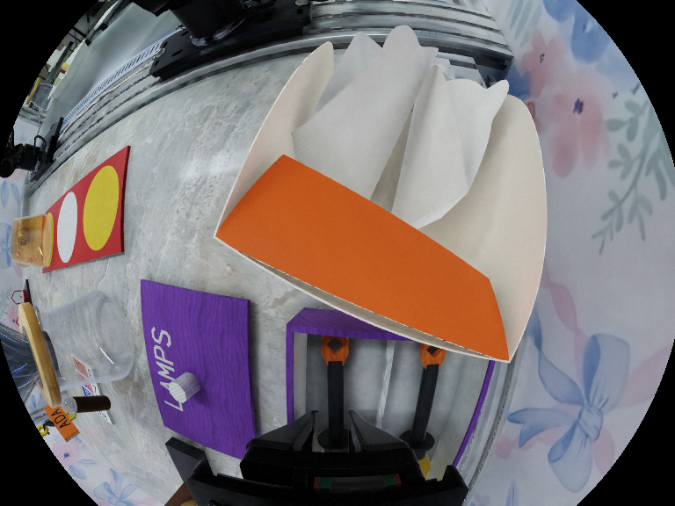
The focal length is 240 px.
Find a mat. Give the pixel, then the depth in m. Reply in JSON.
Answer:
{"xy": [92, 235], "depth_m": 0.187}

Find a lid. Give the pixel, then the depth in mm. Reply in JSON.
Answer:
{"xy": [192, 322], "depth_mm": 166}

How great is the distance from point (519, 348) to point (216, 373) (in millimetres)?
289

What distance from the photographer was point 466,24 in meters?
0.155

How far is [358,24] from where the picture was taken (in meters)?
0.161

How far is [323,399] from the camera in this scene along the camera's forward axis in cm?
15.9

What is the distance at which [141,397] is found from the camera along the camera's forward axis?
18.6 cm

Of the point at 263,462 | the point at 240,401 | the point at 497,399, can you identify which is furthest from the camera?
the point at 497,399

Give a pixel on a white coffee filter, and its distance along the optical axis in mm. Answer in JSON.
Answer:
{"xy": [442, 147], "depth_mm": 55}

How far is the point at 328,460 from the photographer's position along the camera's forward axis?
0.067m

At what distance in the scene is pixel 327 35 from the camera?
0.537 feet

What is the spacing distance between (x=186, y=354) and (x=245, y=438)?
95mm

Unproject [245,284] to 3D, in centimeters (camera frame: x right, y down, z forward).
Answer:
(-6.9, 2.3, 17.0)

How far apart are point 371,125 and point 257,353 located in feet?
0.563

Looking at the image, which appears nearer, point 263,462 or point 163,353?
point 263,462

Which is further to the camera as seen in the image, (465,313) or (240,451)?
(240,451)

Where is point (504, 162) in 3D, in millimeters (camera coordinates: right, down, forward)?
(45, -24, 50)

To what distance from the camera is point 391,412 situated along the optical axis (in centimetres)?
15.4

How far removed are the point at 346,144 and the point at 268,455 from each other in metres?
0.118

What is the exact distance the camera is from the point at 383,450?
0.073 metres
